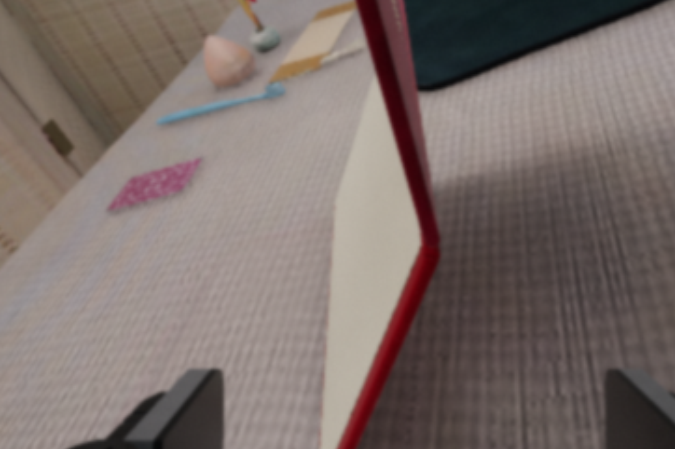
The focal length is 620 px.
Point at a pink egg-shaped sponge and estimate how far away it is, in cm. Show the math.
Position in the image: (228, 60)
Opposite edges: (205, 61), (254, 61)
Span in pixels = 254 − 205 = 49 px
Physical span ≈ 6.1 cm
Distance = focal length × physical span / span in pixels = 620 × 6.1 / 49 = 77.2 cm
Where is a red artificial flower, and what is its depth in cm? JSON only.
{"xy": [248, 12], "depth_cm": 84.2}
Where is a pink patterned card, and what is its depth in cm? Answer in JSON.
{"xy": [155, 185], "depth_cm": 63.0}
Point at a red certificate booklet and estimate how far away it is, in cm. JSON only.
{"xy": [385, 179], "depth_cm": 28.0}
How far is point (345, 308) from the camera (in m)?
0.30
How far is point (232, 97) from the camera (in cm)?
76.5
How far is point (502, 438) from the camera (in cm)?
27.4
